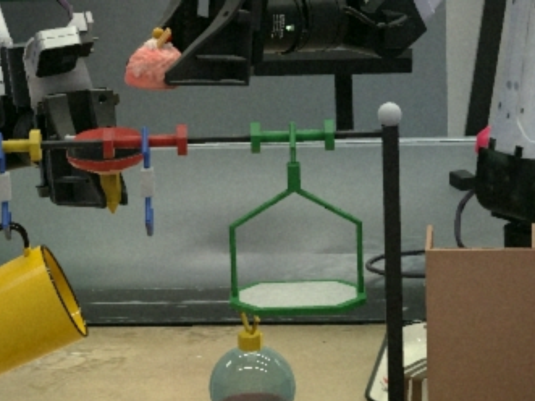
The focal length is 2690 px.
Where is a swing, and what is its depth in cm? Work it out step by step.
Pixel: (298, 290)
Edge pixels: (292, 121), (298, 315)
Apparent span = sqrt((298 - 292)^2 + (315 - 121)^2) = 194 px
Real span: about 16.3 cm
Distance = focal length * real span / apparent span = 2690 * 16.3 / 194 = 226.0 cm
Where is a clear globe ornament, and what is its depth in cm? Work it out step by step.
Pixel: (238, 387)
Edge pixels: (212, 374), (293, 374)
Apparent span = 293 - 212 = 81 px
Real span: about 7.4 cm
Distance = focal length * real span / apparent span = 2690 * 7.4 / 81 = 245.8 cm
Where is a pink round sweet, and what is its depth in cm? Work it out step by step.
Pixel: (144, 67)
Edge pixels: (131, 57), (175, 60)
Apparent span = sqrt((175 - 131)^2 + (60 - 57)^2) = 44 px
Real span: about 4.0 cm
Distance = focal length * real span / apparent span = 2690 * 4.0 / 44 = 244.5 cm
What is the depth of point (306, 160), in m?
3.38
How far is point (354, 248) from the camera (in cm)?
299.7
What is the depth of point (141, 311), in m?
2.80
